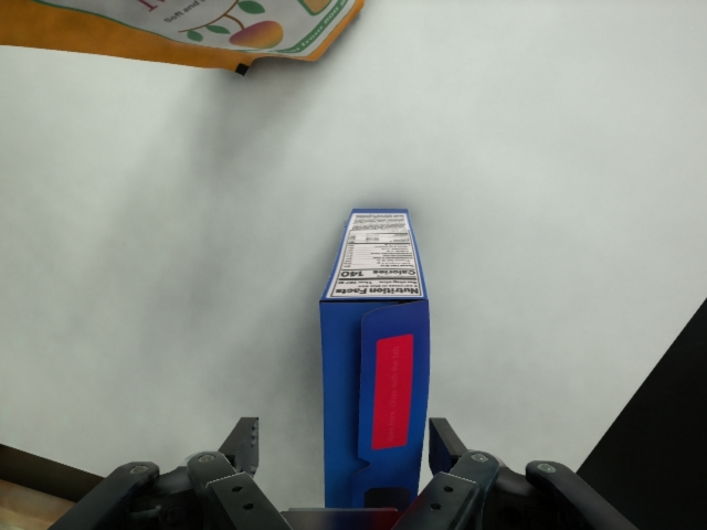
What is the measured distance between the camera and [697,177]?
248mm

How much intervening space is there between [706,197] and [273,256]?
11.22 inches

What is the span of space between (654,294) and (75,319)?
0.448 meters

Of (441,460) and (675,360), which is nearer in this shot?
(441,460)

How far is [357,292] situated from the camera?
5.73 inches

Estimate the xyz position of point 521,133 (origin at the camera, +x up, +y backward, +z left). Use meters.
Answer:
(0.082, -0.249, -0.104)

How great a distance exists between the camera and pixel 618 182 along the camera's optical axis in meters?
0.254

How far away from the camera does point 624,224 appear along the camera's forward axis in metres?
0.262

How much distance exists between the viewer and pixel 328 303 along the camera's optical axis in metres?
0.142

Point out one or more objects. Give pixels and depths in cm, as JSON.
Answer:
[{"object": "blue cardboard carton", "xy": [362, 444], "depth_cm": 15.7}]

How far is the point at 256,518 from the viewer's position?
0.091 m

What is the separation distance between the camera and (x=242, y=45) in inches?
7.40

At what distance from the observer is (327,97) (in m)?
0.252

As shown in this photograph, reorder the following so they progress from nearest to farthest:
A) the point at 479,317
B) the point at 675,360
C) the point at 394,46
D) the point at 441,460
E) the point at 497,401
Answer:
the point at 441,460 → the point at 394,46 → the point at 479,317 → the point at 497,401 → the point at 675,360

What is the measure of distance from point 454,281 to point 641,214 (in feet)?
0.406

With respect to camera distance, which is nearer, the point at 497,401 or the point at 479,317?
the point at 479,317

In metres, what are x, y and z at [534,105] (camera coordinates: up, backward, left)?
(0.097, -0.243, -0.109)

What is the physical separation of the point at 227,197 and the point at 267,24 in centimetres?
13.3
